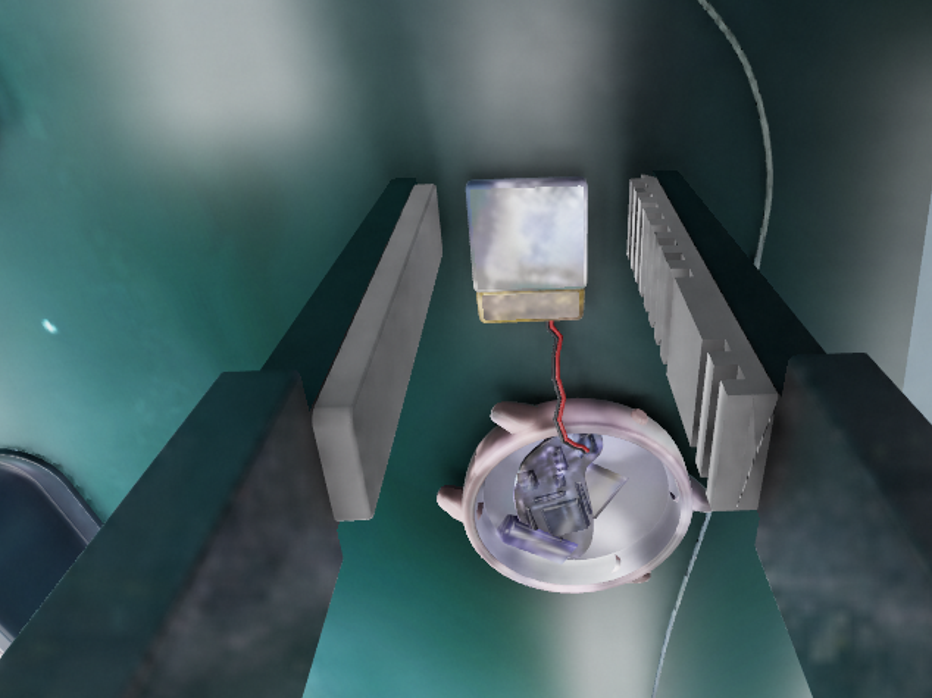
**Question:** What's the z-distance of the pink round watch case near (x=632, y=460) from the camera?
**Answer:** The pink round watch case near (x=632, y=460) sits 0.124 meters from the camera.

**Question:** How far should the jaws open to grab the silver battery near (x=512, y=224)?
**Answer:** From the image, the width of the silver battery near (x=512, y=224) is estimated at 0.018 meters.

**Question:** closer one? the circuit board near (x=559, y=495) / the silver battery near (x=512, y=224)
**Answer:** Between the circuit board near (x=559, y=495) and the silver battery near (x=512, y=224), the lens is nearest to the silver battery.

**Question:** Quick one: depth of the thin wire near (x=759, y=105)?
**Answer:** The camera sees the thin wire near (x=759, y=105) at a depth of 0.096 meters.

